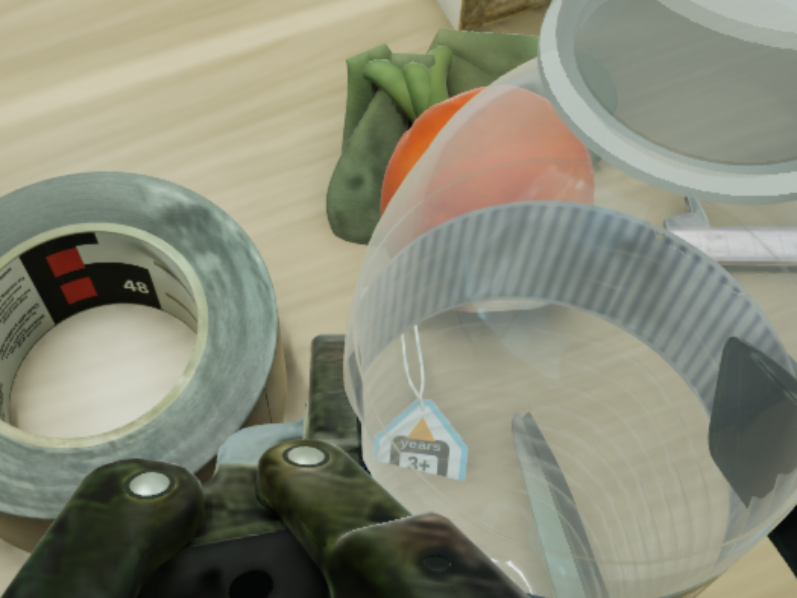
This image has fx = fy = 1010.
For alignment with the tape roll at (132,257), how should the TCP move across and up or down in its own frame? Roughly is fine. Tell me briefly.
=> Shift 10 centimeters left and 4 centimeters down.
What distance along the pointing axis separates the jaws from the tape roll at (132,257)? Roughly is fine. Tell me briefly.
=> 18 centimeters in the pointing direction.
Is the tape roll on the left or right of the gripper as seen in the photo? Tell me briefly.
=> Pretty sure it's left.
